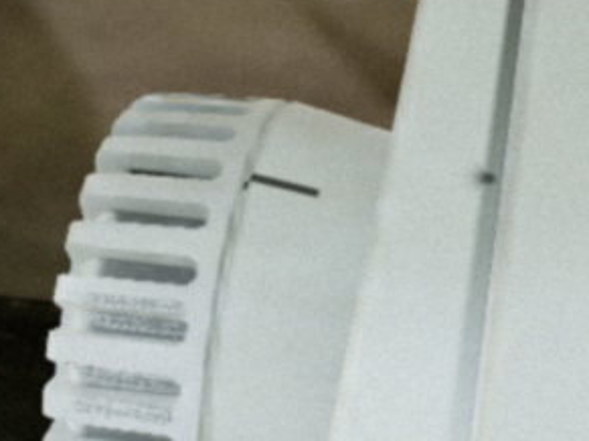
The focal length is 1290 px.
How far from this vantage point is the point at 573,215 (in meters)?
0.119

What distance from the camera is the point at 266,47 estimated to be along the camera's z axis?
0.583m

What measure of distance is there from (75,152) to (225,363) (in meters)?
0.545

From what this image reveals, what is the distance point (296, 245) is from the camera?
0.136m

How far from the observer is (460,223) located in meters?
0.126

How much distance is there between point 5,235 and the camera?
73.3 cm

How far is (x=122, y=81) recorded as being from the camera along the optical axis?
61.9 centimetres

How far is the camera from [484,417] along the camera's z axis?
10.6 centimetres

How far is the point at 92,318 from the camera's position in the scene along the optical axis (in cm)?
13.8

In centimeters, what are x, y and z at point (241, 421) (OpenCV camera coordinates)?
(-0.5, 2.1, 13.3)

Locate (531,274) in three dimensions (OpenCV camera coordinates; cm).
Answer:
(2.1, 0.5, 11.5)

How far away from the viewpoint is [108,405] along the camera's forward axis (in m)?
0.135

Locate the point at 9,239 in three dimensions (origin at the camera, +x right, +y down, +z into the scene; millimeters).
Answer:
(-157, 11, 736)
